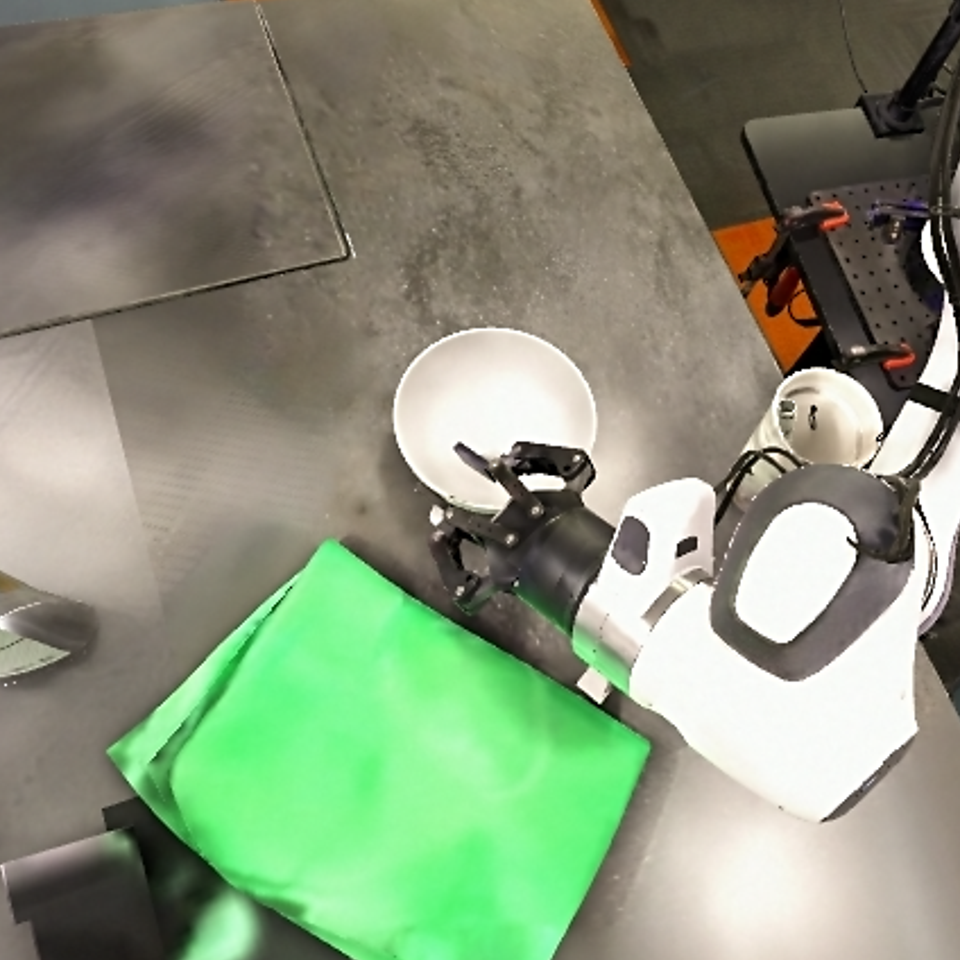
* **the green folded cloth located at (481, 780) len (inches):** 14
